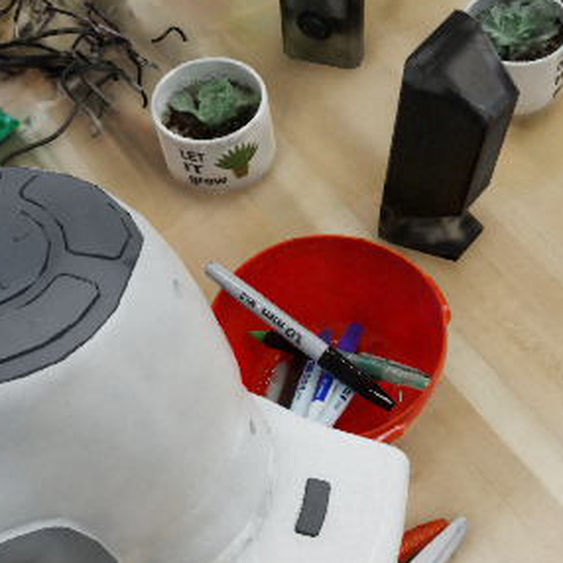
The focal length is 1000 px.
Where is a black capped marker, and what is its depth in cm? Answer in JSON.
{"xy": [280, 317], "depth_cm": 56.5}
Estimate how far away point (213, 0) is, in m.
0.817
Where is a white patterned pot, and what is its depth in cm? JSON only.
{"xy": [197, 130], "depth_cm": 69.7}
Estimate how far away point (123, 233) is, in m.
0.245
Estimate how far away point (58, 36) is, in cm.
80.5
